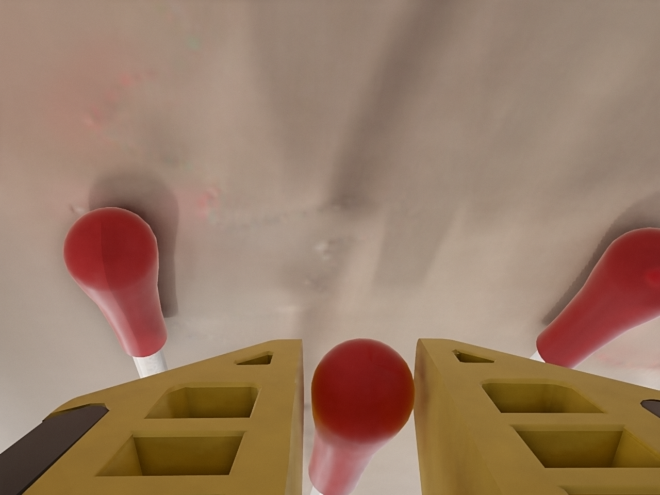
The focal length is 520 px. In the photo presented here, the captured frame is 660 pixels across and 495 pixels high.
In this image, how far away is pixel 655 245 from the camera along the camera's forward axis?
8.9 cm

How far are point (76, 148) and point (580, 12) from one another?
7.8 cm

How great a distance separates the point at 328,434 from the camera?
3.00 inches

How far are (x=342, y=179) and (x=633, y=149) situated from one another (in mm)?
48

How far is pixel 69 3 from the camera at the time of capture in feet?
0.22

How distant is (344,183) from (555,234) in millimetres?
43

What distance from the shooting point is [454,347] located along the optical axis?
0.08 meters

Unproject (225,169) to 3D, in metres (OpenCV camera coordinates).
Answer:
(-0.018, -0.013, 0.089)

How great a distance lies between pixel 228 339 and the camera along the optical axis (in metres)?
0.13

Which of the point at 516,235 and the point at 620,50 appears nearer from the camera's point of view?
the point at 620,50

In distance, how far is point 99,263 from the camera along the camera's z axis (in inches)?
3.36

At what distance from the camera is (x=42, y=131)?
8.3 cm

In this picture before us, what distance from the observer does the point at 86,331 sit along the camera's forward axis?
0.415 ft

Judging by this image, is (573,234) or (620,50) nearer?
(620,50)

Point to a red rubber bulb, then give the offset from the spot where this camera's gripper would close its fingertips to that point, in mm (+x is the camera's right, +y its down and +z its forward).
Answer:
(344,381), offset (-3, 0, -15)

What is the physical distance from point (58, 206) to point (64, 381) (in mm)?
72

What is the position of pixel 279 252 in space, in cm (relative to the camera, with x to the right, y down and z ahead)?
(-1.0, 0.1, 10.5)

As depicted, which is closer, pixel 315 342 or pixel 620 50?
pixel 620 50
